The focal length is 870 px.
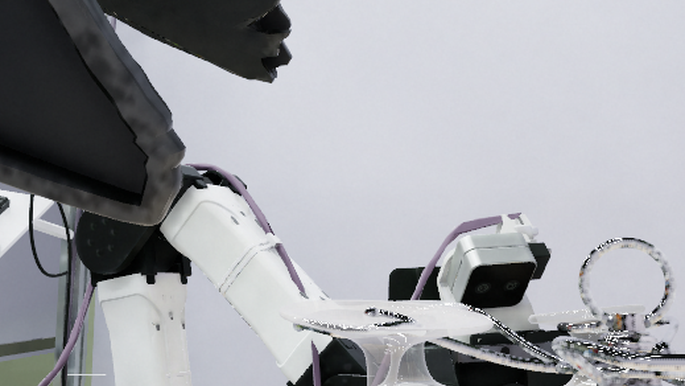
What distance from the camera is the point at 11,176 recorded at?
0.11m

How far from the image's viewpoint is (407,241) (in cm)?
102.5

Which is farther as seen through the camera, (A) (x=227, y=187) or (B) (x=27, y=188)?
(A) (x=227, y=187)

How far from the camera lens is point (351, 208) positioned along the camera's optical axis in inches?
41.07

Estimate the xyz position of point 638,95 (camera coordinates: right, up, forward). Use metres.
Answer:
(0.329, 0.108, 0.988)

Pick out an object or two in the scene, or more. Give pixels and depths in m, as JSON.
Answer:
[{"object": "clear wine glass", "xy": [331, 312], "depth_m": 0.299}]

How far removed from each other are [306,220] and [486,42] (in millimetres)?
297

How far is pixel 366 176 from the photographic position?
1.04 m

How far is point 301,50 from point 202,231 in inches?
17.23

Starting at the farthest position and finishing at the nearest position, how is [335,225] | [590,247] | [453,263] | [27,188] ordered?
1. [335,225]
2. [590,247]
3. [453,263]
4. [27,188]

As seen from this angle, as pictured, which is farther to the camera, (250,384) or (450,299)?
(250,384)

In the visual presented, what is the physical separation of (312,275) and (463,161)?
0.23 meters

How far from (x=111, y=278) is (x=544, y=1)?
0.59 meters

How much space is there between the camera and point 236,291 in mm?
680

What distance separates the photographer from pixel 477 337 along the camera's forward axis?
528mm

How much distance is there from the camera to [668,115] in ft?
3.21

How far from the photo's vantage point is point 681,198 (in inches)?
38.07

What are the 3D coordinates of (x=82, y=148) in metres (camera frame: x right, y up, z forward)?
(-0.035, 0.006, 0.116)
